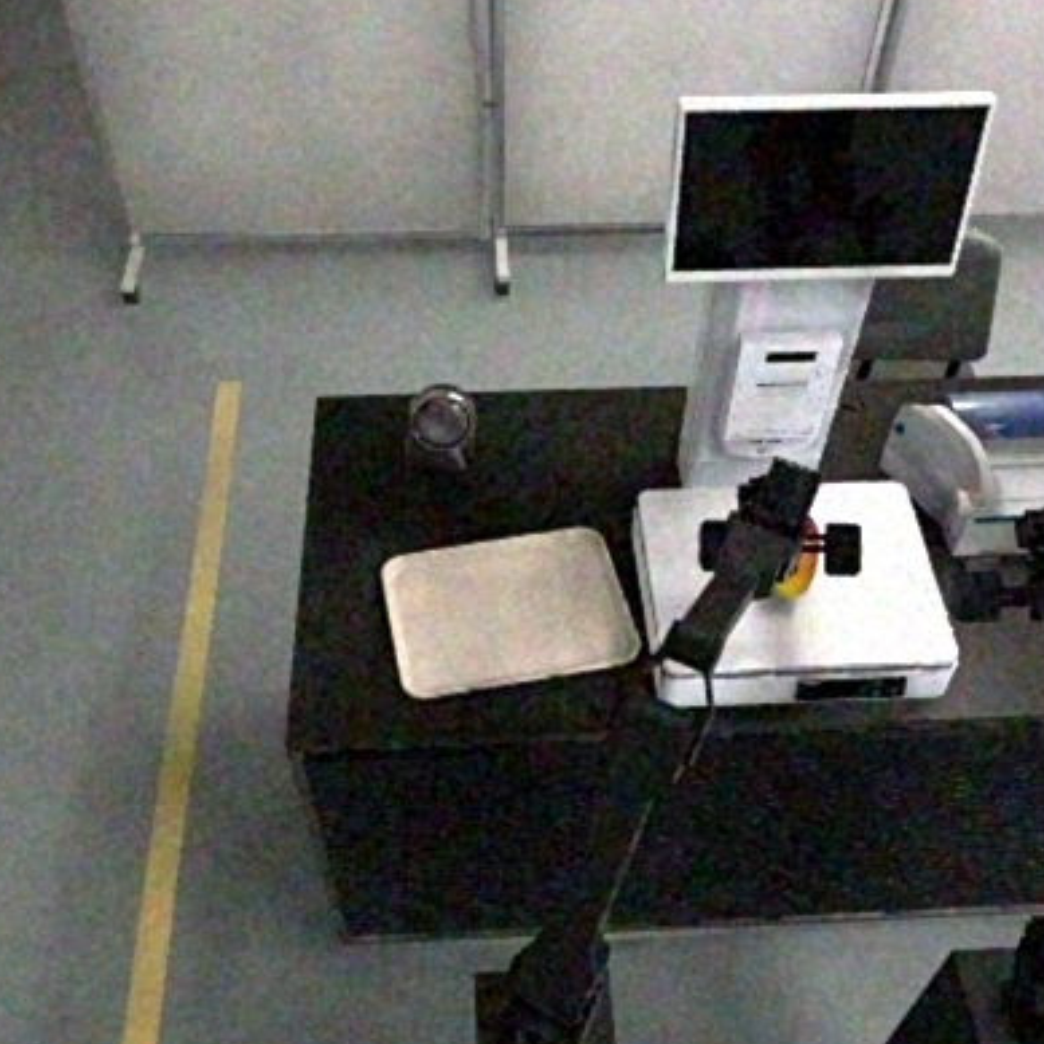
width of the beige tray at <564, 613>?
approximately 0.31 m
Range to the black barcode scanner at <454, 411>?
approximately 1.69 m
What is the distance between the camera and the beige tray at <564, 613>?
approximately 1.60 m
